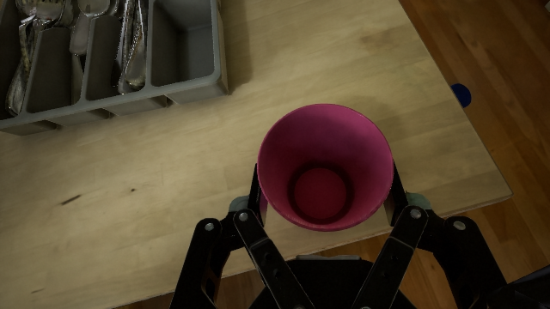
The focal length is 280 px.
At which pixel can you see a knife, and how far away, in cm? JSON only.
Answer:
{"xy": [119, 59], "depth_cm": 29.5}

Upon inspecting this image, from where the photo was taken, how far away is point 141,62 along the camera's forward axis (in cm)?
27.8

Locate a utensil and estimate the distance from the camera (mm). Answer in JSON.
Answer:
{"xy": [67, 10], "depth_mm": 327}

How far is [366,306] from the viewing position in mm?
107

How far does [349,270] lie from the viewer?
0.124 metres

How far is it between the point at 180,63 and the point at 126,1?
114 mm

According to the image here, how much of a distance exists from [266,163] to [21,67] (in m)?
0.328

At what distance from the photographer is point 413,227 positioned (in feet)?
0.433

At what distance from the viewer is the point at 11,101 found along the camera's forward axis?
0.972ft

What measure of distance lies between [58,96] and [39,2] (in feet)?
0.429

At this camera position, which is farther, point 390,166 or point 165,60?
point 165,60

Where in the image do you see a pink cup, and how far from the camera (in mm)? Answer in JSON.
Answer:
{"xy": [320, 190], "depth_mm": 234}

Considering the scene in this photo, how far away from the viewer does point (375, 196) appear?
0.542 feet

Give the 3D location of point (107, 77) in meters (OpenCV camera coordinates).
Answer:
(-0.175, -0.080, 0.288)

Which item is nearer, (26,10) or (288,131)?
(288,131)

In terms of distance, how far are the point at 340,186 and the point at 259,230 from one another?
0.367 feet

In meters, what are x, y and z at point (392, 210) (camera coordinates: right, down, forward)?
(0.065, 0.031, 0.152)

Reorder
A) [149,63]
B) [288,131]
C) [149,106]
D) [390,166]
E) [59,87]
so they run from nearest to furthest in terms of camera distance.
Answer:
[390,166] → [288,131] → [149,63] → [149,106] → [59,87]

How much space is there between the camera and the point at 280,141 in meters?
0.186

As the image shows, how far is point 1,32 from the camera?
30.9cm
